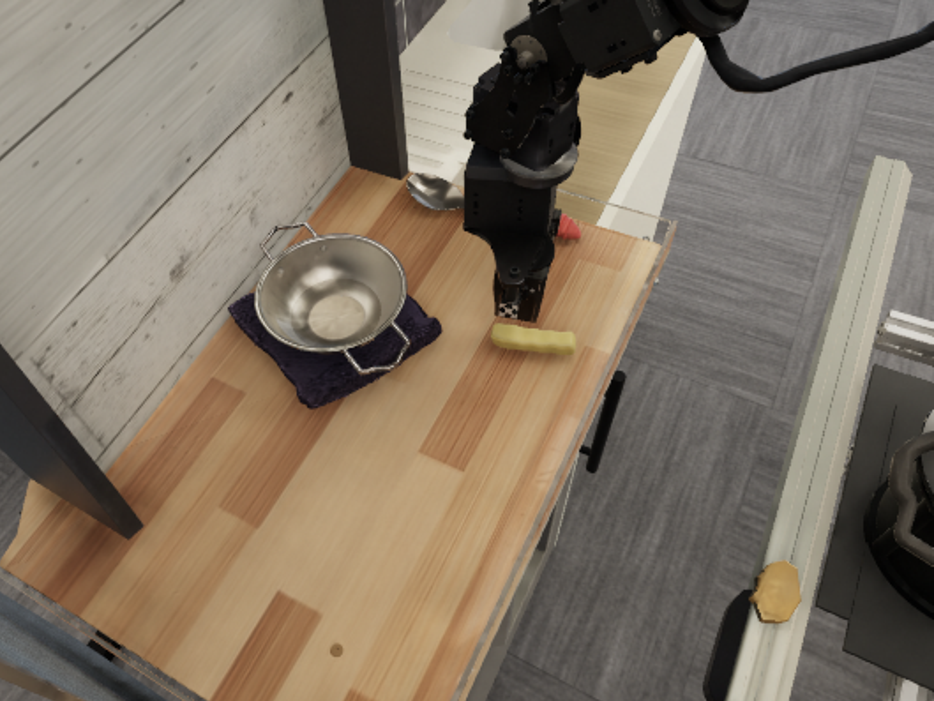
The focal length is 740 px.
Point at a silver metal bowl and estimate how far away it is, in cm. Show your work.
Pixel: (323, 304)
Edge pixels: (259, 278), (397, 314)
Apparent span = sqrt((397 - 259)^2 + (314 - 278)^2) = 143 px
True span: about 9.7 cm
Distance = focal length * true span / apparent span = 740 * 9.7 / 143 = 50.2 cm
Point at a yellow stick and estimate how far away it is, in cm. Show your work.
Pixel: (530, 343)
Edge pixels: (491, 334), (575, 345)
Apparent span = sqrt((575 - 491)^2 + (345 - 334)^2) = 85 px
True span: about 5.3 cm
Distance = focal length * true span / apparent span = 740 * 5.3 / 85 = 46.1 cm
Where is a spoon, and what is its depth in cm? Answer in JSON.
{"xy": [435, 193], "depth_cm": 57.6}
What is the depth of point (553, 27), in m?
0.303
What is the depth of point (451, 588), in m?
0.401
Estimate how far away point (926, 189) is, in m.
1.310
